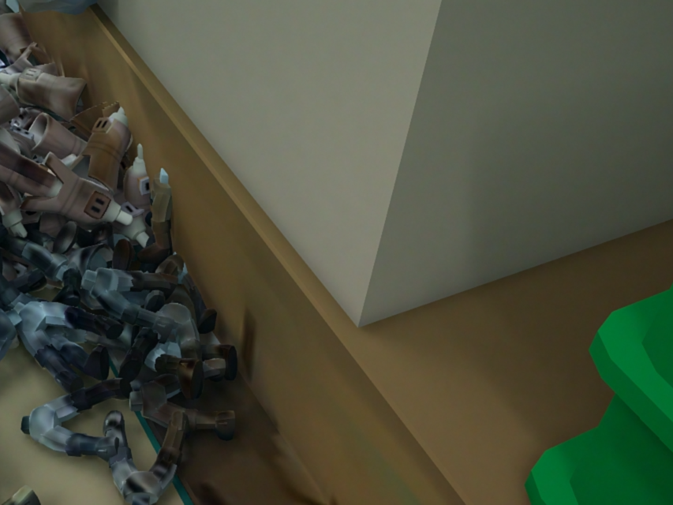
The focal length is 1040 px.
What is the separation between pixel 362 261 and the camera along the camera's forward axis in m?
0.371

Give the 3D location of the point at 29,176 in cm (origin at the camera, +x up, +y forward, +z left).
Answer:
(3.5, 47.6, 14.1)

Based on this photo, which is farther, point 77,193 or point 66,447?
point 77,193

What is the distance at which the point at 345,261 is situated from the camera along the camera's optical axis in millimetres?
382

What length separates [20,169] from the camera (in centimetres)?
47.5

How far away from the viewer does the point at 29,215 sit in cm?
49.6

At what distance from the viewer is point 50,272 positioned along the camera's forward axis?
0.474m

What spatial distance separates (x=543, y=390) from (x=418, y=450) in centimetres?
5.6

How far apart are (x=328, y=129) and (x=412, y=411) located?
10.4 centimetres

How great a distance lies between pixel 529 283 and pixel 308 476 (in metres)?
0.123

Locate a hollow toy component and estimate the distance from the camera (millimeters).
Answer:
(68, 94), 545 millimeters

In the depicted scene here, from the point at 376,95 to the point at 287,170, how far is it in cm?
7.4

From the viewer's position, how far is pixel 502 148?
362 millimetres

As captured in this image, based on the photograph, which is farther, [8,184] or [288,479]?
[8,184]

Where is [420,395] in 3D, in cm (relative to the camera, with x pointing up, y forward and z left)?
(-5.1, 36.6, -3.0)

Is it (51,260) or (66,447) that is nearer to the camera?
(66,447)

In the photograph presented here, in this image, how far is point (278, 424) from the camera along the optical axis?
0.449 m

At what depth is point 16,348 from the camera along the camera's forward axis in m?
0.466
